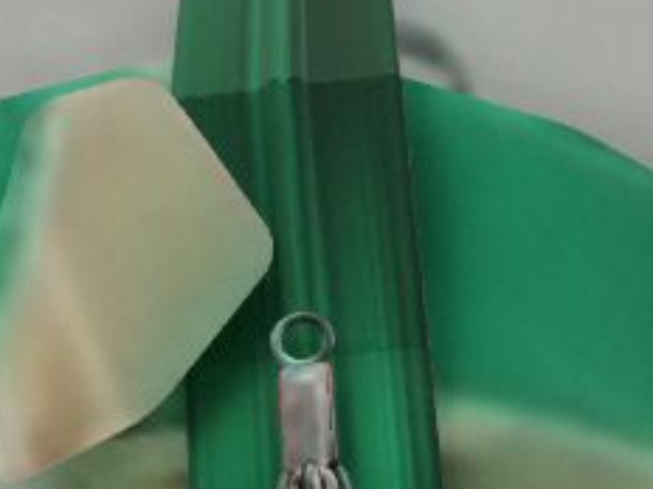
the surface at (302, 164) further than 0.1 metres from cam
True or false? True
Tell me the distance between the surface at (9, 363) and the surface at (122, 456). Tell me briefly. From the surface at (9, 363) to the surface at (122, 456) it is 0.015 metres.
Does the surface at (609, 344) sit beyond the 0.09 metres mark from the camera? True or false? True
